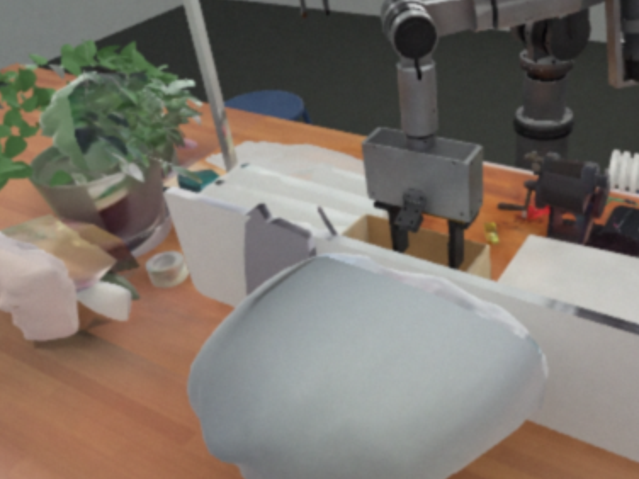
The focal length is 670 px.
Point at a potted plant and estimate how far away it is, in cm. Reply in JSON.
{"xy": [90, 184], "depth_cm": 109.6}
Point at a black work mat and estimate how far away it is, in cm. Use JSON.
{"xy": [633, 226], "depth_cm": 119.6}
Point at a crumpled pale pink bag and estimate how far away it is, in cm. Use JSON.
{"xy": [51, 315], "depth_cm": 98.0}
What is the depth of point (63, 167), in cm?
119.0
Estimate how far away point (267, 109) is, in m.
2.382
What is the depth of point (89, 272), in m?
1.047
